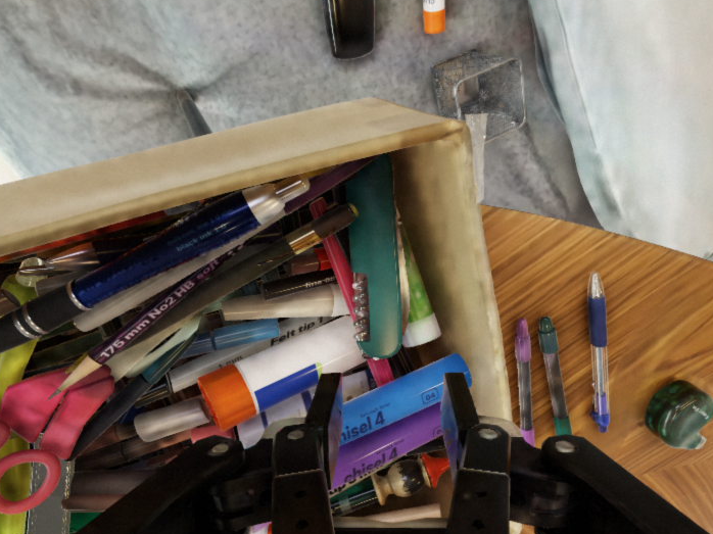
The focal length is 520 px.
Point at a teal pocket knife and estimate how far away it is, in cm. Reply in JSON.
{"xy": [377, 244], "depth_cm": 22.1}
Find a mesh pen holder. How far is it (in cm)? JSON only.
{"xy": [463, 80], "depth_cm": 64.1}
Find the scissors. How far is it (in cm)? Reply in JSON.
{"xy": [21, 408], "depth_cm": 20.8}
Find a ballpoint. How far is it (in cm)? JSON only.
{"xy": [163, 248], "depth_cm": 17.9}
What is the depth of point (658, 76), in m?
0.621
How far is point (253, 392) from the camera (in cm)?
23.0
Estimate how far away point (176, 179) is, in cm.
16.4
